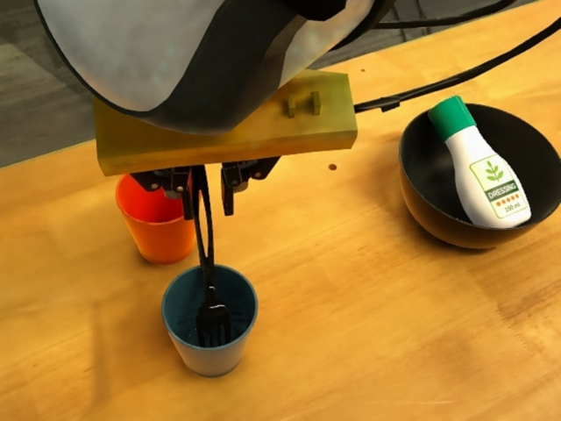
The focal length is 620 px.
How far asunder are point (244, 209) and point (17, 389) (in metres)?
0.276

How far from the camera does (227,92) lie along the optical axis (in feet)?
0.606

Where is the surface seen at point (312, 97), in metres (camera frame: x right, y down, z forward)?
(0.016, -0.058, 0.318)

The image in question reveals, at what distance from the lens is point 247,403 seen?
53.4cm

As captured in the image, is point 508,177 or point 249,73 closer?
point 249,73

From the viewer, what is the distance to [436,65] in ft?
2.691

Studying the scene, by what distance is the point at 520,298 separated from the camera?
24.18 inches

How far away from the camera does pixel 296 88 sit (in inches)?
12.73

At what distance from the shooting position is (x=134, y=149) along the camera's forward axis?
0.994 ft

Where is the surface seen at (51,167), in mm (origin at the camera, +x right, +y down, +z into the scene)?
(-251, -47, 676)

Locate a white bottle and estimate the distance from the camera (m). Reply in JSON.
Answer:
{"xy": [477, 187], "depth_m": 0.614}

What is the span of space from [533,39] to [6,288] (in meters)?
0.499

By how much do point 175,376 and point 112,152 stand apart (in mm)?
300

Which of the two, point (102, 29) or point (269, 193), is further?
point (269, 193)

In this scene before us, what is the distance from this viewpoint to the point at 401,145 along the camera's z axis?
0.644 metres

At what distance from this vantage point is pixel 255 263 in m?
0.619

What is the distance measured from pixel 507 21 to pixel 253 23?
831 mm

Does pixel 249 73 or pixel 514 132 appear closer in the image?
pixel 249 73

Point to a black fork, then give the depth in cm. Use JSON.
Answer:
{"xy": [211, 317], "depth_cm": 50.9}
